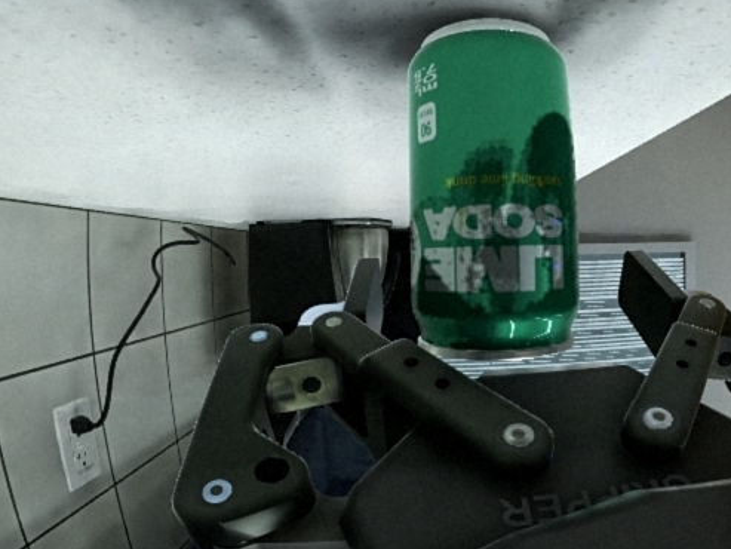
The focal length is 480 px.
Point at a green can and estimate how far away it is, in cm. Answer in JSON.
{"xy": [506, 149], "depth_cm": 13.4}
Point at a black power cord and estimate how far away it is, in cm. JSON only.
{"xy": [79, 422], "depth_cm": 47.6}
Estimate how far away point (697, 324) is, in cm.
10.7
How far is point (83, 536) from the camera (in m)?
0.45
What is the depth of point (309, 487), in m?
0.07
